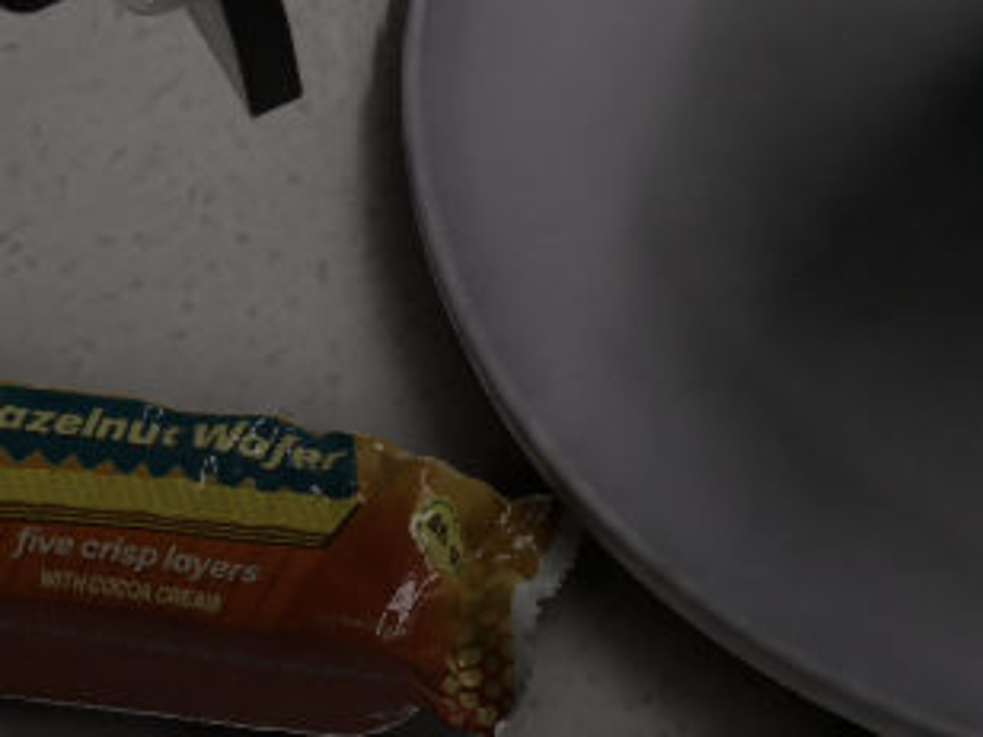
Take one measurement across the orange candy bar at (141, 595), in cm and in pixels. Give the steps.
True span ≈ 4.6 cm
Edge pixels: (119, 710), (179, 408)
Span in pixels = √((179 − 119)² + (710 − 408)²) = 308 px
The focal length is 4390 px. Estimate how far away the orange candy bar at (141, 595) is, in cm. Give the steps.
Depth = focal length × true span ÷ span in pixels = 4390 × 4.6 ÷ 308 = 65.6 cm
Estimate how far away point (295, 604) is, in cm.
64.4
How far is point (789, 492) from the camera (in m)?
0.68
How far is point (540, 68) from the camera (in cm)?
72.8
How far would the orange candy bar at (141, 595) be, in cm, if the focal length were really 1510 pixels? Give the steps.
Depth = focal length × true span ÷ span in pixels = 1510 × 4.6 ÷ 308 = 22.6 cm
